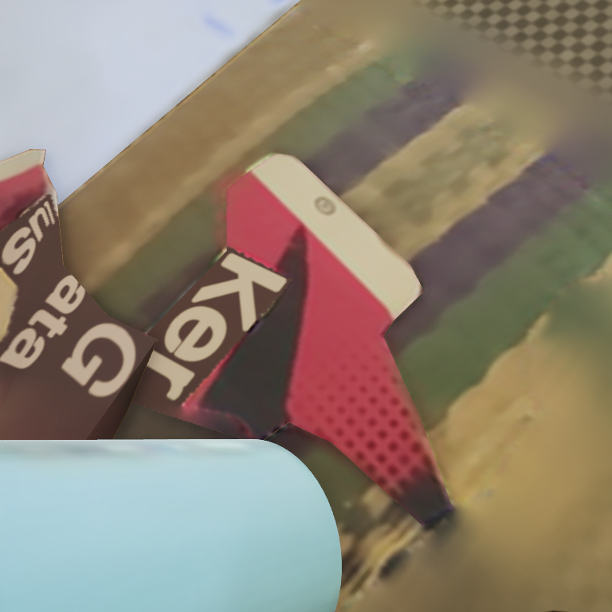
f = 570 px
**Question:** Guess how far the spot at x=199, y=392 is from the lens. A rough figure will do. Write numbers in words.
**Answer:** Thirty-two centimetres.

**Question:** Now find how far the spot at x=199, y=392 is from the spot at x=36, y=562. A rough figure will do. Write numbers in words.
**Answer:** Eighteen centimetres.

**Question:** How far into the scene is the flat red cardboard at x=279, y=267, counting from the camera? A rough figure will do. Write numbers in words.
**Answer:** Thirty-four centimetres.

**Question:** Could you tell me how far apart the flat red cardboard at x=279, y=267 and the spot at x=41, y=318 really are? A rough figure will do. Write numbers in words.
**Answer:** Fourteen centimetres.

**Question:** Depth-wise, the spot at x=70, y=525 or the spot at x=252, y=610: which comes first?
**Answer:** The spot at x=70, y=525.

**Question:** The spot at x=41, y=318 nearer to the lens than the spot at x=13, y=488? Answer yes or no.
**Answer:** No.

